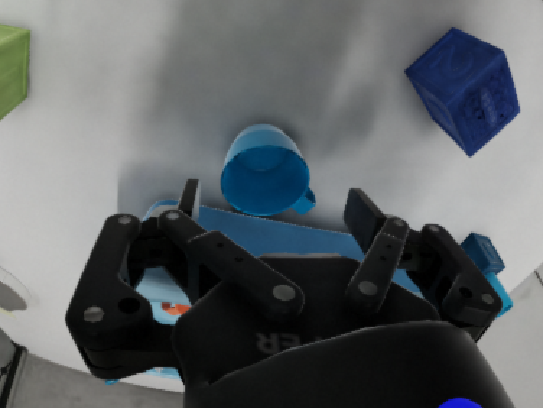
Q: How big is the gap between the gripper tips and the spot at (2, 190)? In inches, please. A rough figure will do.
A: 11 in
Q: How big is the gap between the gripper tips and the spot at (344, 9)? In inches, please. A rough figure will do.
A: 5 in
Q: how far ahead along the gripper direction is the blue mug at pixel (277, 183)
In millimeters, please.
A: 35 mm
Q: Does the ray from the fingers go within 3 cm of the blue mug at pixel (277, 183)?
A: yes
